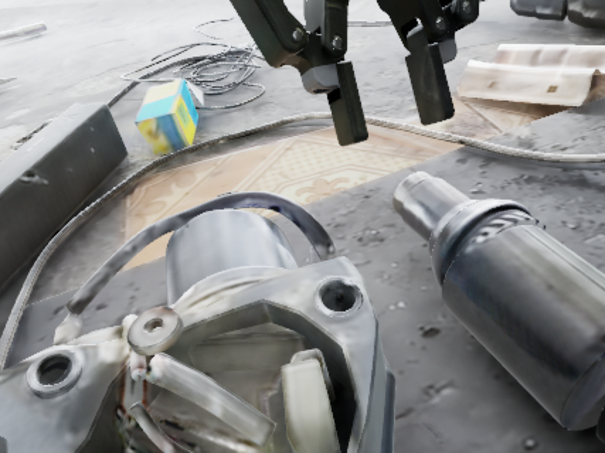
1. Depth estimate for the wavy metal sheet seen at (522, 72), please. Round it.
43 cm
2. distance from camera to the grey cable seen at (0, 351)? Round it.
27 cm
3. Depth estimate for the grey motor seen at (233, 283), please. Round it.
18 cm
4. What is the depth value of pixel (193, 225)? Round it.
24 cm
